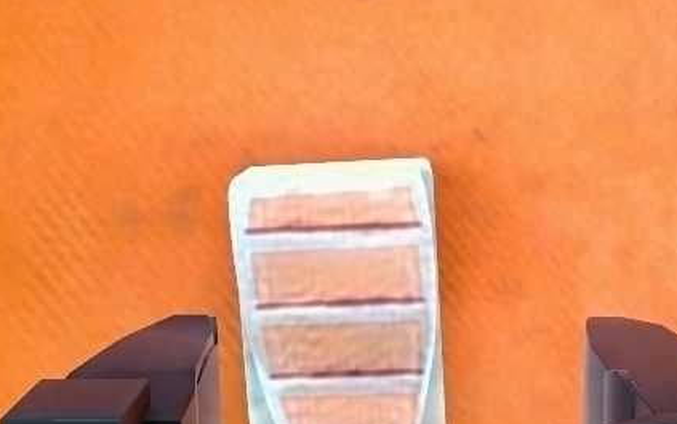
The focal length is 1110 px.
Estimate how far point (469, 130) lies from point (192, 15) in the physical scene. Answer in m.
0.056 m.
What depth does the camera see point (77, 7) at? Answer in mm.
213 mm.
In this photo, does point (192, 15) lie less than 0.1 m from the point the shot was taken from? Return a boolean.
False
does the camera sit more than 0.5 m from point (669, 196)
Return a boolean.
False
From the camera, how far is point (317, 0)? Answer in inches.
8.3 in.
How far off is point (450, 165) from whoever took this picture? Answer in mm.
213 mm.
